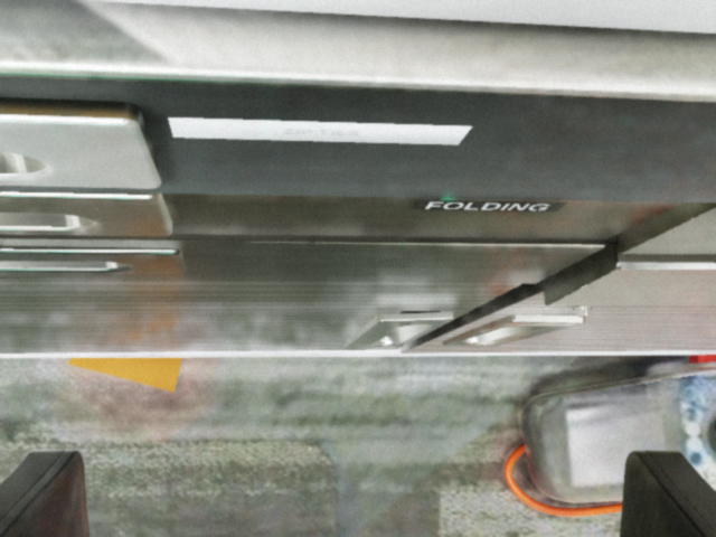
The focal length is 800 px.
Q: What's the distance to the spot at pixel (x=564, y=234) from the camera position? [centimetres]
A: Approximately 33.7 cm.
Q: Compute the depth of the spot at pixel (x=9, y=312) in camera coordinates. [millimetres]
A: Somewhere near 518 mm.
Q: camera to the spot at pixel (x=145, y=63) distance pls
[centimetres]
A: Depth: 15.1 cm.
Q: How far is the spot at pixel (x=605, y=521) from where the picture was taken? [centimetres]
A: It's about 101.8 cm away.
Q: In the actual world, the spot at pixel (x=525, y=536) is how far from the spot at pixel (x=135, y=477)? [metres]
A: Estimated: 0.485 m.
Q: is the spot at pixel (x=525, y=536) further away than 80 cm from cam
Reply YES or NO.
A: YES.
